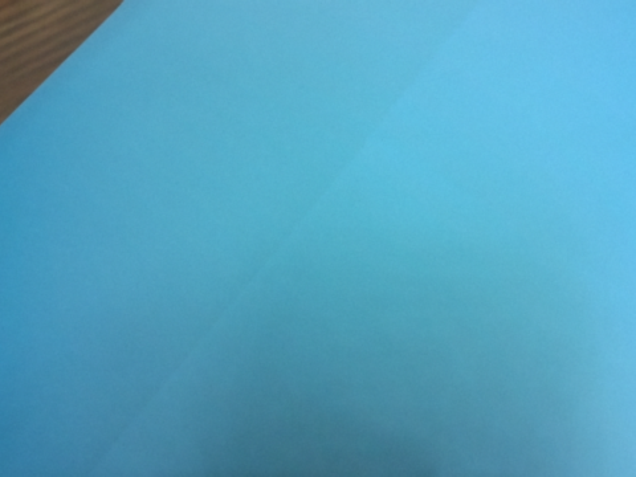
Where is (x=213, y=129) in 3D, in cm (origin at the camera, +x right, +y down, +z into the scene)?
(-1.6, -1.7, 14.1)

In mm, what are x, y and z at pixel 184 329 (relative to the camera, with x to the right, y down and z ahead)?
(-18, 12, 124)

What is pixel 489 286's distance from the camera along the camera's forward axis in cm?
11.5

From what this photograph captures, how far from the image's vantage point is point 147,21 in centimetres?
15.9

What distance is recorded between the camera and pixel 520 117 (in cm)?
12.3

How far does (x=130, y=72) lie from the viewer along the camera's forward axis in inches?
6.06

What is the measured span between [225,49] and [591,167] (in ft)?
0.21

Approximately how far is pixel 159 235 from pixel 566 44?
65 mm

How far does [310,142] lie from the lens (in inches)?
5.21

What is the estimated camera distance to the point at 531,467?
0.10 m

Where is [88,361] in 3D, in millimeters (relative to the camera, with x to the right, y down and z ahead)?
(-32, 17, 127)

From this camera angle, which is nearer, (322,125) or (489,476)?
(489,476)

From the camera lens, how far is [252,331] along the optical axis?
0.12m

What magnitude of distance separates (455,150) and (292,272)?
28 mm

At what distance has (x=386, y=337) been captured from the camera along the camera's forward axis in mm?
115

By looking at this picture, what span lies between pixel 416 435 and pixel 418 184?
0.115 ft

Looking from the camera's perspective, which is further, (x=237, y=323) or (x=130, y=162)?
(x=130, y=162)

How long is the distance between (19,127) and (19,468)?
0.202 feet

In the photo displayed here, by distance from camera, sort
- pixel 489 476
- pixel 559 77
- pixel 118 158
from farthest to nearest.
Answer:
pixel 118 158, pixel 559 77, pixel 489 476

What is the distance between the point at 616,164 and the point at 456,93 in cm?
2.5

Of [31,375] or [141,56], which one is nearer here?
[31,375]

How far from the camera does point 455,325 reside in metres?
0.11

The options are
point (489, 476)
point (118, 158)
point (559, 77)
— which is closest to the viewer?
point (489, 476)
